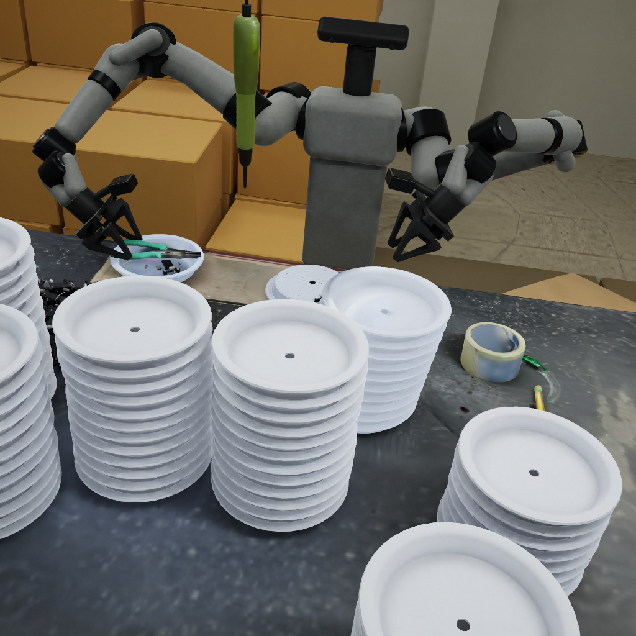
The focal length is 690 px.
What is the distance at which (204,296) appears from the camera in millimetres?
1286

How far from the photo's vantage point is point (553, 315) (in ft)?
4.40

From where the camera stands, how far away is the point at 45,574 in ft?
2.57

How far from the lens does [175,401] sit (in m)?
0.84

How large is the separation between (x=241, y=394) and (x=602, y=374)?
731 millimetres

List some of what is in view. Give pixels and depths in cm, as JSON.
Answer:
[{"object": "green handled pliers", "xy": [191, 254], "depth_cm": 134.7}, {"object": "round white dish", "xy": [402, 290], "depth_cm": 102.2}]

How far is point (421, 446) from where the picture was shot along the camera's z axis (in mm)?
1006

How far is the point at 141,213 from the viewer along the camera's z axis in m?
2.72

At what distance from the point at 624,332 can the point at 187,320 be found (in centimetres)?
87.5

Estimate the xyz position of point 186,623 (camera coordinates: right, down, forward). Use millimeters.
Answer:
(-143, 330, 747)

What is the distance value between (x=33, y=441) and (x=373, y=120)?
0.93m

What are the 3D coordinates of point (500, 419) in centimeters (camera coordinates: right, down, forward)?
(22.0, 12.2, 83.4)

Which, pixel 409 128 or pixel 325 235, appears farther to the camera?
pixel 325 235

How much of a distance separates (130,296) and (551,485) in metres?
0.55

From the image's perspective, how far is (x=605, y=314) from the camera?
53.54 inches

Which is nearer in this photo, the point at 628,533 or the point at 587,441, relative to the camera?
the point at 587,441

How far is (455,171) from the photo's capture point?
1130 mm

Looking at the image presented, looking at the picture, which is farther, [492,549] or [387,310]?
[387,310]
